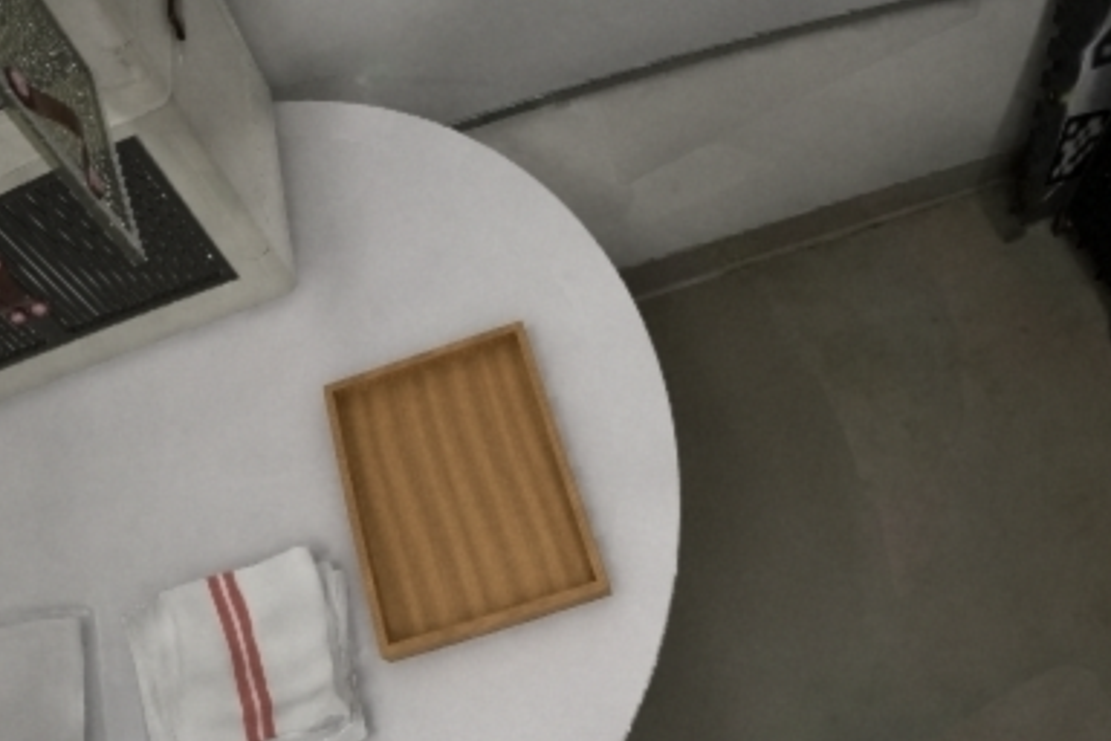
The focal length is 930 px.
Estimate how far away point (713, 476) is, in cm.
149.4
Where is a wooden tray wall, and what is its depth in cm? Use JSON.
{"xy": [464, 629], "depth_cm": 65.9}
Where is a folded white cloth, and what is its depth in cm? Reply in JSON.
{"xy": [30, 690], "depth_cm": 67.8}
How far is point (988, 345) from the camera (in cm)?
154.7
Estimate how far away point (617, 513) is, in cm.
71.5
